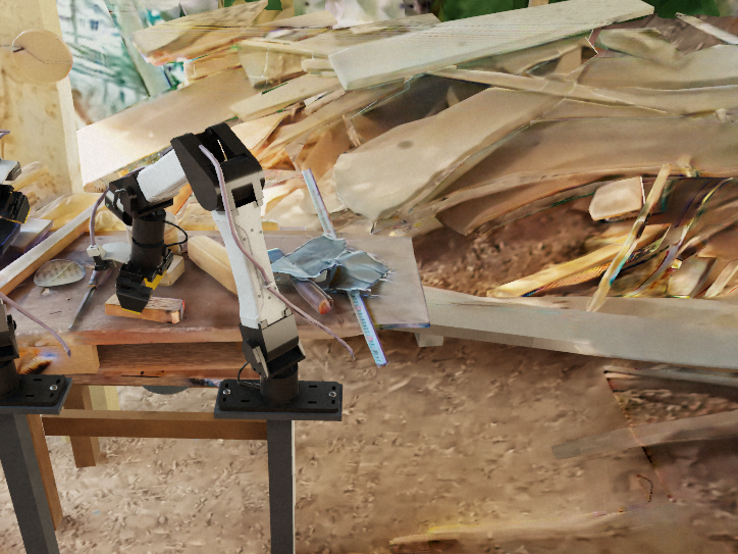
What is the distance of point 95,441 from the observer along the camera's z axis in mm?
2366

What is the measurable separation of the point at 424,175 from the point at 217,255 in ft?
5.009

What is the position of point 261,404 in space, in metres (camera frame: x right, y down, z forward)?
(-0.177, 0.209, 1.390)

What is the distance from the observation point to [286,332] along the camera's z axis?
1.351 meters

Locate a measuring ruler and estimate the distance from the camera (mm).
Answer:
(370,331), 1588 mm

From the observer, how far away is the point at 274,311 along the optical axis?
1335 mm

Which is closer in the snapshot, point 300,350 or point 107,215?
point 300,350

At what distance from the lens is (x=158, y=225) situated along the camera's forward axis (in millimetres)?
1495

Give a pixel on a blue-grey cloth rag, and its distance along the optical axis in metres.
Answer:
(349, 263), 1.757 metres

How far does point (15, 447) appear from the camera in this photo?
4.746 ft

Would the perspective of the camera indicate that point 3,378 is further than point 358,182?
No

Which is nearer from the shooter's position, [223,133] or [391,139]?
[223,133]

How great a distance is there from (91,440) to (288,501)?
1012 mm

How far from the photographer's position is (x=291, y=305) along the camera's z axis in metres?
1.346

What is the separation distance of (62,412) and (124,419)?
0.506 ft

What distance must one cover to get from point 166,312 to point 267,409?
0.322m

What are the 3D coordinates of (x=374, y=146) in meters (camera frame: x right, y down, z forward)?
(0.022, -0.506, 3.283)

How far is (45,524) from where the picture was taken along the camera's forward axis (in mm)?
1573

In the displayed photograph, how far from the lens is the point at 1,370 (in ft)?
4.439

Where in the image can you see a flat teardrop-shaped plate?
[47,278]
